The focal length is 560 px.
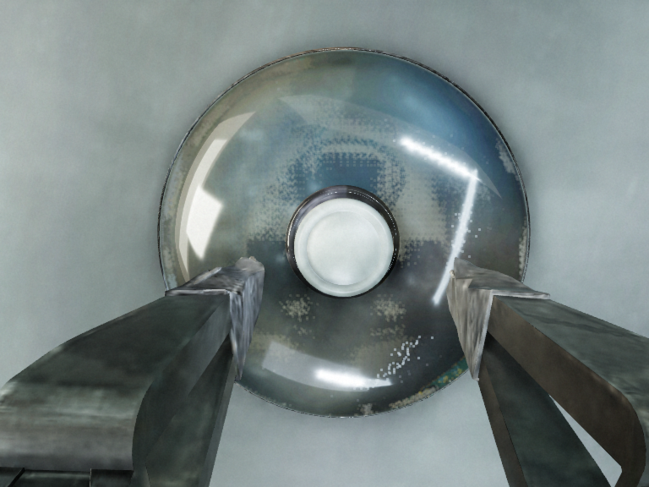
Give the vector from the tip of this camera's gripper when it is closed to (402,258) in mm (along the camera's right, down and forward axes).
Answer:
(14, -3, 12)

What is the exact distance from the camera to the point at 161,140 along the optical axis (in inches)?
6.90

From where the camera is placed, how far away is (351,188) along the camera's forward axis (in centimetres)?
15.9

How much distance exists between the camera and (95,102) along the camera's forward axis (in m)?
0.174

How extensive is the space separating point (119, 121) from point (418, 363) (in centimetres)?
11.8

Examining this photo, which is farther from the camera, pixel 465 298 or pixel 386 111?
pixel 386 111

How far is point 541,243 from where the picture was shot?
0.178 meters

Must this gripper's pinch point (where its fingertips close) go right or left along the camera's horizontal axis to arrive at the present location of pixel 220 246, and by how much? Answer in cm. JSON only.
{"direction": "left", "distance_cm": 3.9}

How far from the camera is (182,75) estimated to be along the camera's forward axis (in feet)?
0.567

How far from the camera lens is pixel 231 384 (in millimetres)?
128

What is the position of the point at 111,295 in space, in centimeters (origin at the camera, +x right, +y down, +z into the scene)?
(-6.9, 1.7, 18.2)

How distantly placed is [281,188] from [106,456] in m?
0.100

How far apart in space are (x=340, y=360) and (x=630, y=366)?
0.094 m

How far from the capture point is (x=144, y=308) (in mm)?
107

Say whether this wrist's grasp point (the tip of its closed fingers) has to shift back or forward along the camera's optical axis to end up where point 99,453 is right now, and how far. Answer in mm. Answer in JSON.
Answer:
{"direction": "back", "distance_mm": 79}

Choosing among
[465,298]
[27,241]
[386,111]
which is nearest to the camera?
[465,298]

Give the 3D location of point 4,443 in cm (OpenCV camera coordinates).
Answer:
(-4.0, 2.5, 7.1)

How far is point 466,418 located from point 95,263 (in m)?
0.131

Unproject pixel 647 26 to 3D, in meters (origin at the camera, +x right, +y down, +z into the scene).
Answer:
(0.098, -0.066, 0.170)

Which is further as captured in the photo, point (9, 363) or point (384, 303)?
point (9, 363)

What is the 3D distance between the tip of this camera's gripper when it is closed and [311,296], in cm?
2.0

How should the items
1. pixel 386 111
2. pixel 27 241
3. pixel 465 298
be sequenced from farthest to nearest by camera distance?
pixel 27 241 > pixel 386 111 > pixel 465 298

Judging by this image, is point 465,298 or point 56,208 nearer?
point 465,298

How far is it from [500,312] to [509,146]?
7.6cm

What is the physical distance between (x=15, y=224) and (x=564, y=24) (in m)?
0.182

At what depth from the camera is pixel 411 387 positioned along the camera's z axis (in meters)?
0.170

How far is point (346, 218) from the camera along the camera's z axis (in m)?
0.147
